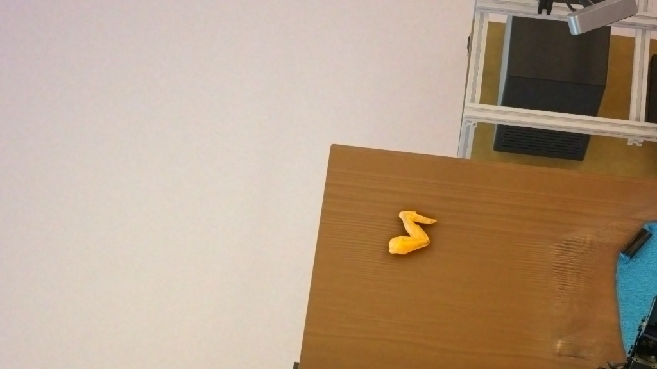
> What is the distance between the camera and the chicken wing seen at (420, 239)?
About 2.31 m
> how much further back is the point at (574, 91) compared to the point at (638, 323)
About 0.45 m
> Give me the depth of the point at (418, 229).
About 2.31 m
> From the camera, how far is the point at (442, 166)?
About 2.36 m
> Work out how far the point at (574, 91) is from the point at (418, 229).
About 0.53 m
